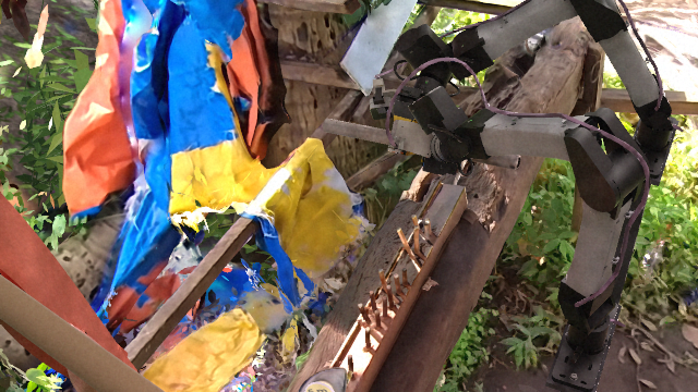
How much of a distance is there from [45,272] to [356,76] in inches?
61.76

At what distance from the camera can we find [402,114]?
5.738 ft

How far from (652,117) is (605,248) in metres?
0.543

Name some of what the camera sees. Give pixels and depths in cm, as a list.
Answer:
- long grey pipe (372, 136): 180.4 cm
- long pegged rack (401, 282): 169.2 cm

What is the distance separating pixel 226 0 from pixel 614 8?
1.084 m

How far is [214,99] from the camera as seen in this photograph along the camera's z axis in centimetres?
256.8

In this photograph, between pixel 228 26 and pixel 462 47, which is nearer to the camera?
pixel 462 47

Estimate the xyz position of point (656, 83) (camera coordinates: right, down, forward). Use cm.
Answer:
(60.3, -22.2, 186.6)

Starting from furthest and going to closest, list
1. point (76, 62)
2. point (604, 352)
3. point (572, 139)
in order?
point (76, 62) > point (604, 352) > point (572, 139)

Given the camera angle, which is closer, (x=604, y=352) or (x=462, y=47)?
(x=604, y=352)

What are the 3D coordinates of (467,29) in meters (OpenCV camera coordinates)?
(0.226, -0.318, 1.818)

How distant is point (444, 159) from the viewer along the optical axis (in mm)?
1600

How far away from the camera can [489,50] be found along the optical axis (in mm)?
1781

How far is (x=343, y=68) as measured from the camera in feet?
7.974

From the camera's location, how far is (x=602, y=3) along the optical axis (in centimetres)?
170.6

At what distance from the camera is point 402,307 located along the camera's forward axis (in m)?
1.665

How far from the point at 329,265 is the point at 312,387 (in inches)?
43.47

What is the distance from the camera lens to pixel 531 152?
1.450 metres
